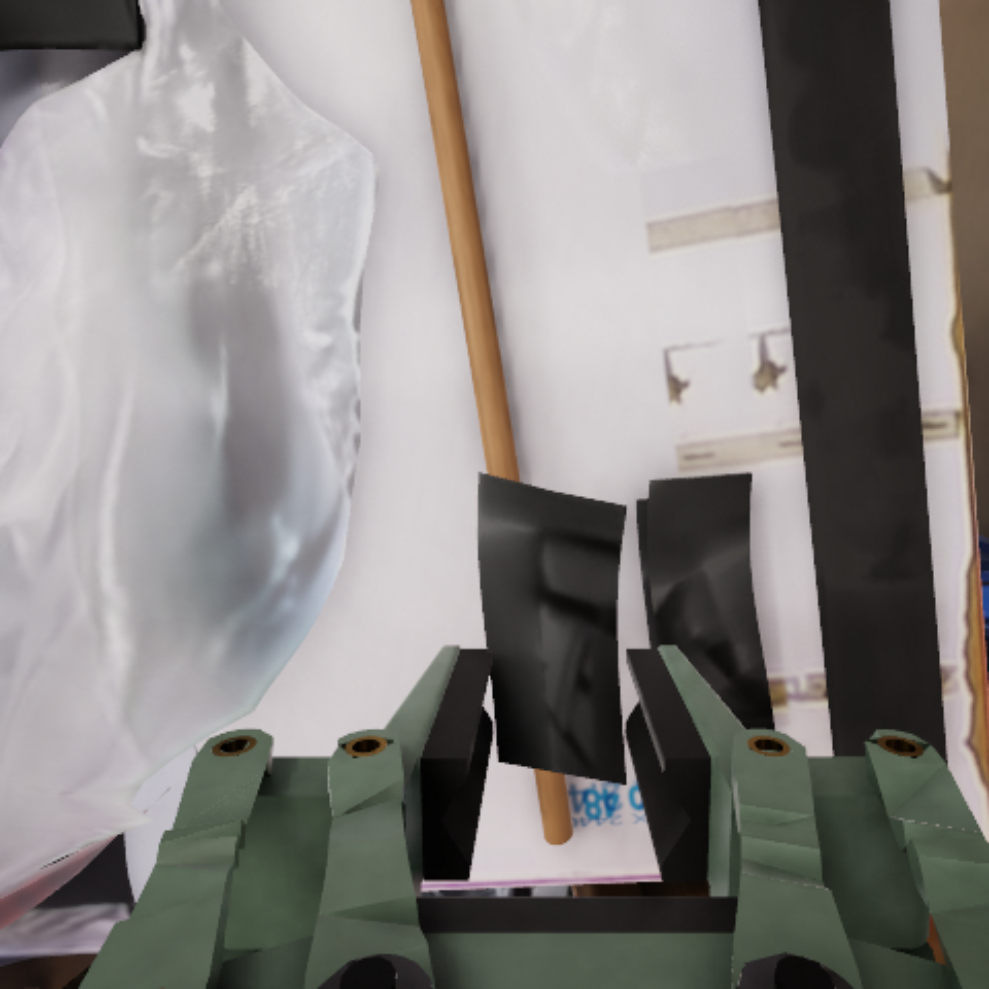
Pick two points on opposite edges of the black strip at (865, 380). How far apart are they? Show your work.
True span ≈ 3.7 cm
Edges: (797, 386), (918, 377)
Apparent span = √((918 − 797)² + (386 − 377)²) = 121 px
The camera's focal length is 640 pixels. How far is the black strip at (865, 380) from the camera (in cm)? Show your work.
Depth = focal length × true span / apparent span = 640 × 3.7 / 121 = 19.6 cm
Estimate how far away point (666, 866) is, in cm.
10.4
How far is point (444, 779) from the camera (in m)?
0.103
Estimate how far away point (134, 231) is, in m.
0.202
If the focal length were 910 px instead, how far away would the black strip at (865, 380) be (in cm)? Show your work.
Depth = focal length × true span / apparent span = 910 × 3.7 / 121 = 27.8 cm
